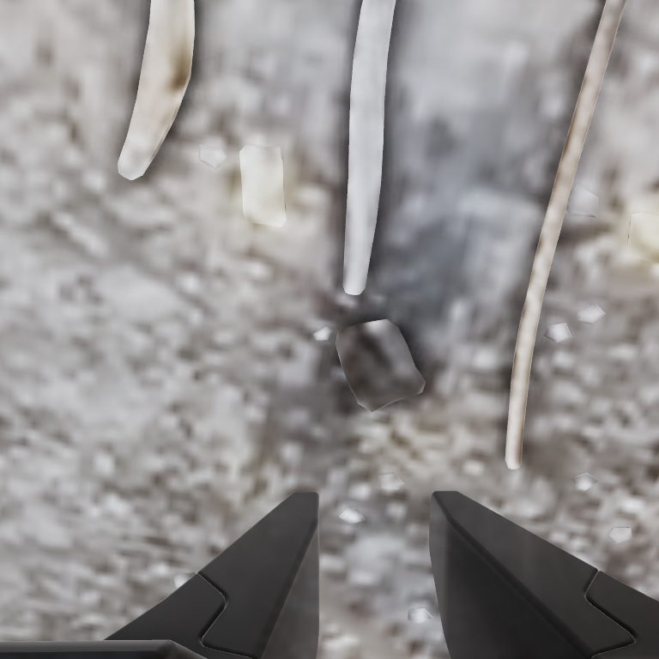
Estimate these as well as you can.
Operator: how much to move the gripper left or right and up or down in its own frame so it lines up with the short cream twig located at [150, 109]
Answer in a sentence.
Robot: The in-plane displacement from the gripper axis to the short cream twig located at [150, 109] amounts to 3.9 cm left and 6.6 cm up.
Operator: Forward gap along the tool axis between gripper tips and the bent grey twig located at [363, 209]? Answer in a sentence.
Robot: It's 3.0 cm.
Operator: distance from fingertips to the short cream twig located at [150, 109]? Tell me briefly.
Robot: Roughly 8.2 cm.
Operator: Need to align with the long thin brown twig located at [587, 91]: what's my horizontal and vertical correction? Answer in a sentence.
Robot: Shift 4.0 cm right and 6.9 cm up.
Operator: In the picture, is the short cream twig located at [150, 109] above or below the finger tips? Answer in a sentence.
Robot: In the picture, the short cream twig located at [150, 109] is above the finger tips.
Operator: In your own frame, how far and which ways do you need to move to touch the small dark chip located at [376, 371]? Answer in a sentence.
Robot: Move 0.2 cm right, 1.7 cm up and 2.9 cm forward.
